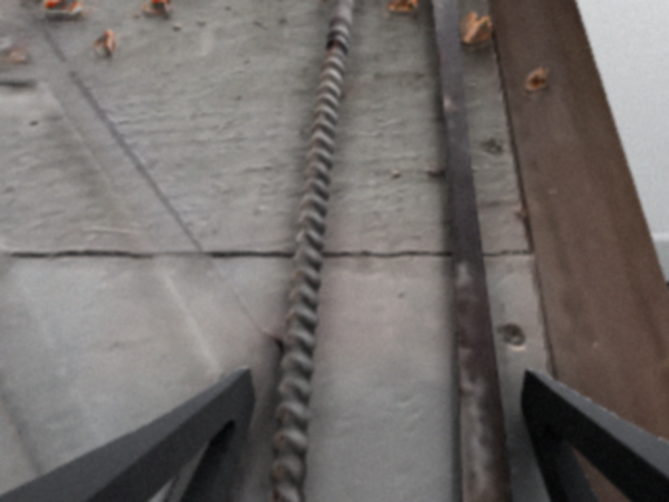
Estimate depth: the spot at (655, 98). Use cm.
116.4
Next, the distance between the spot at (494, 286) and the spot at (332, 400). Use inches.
2.7
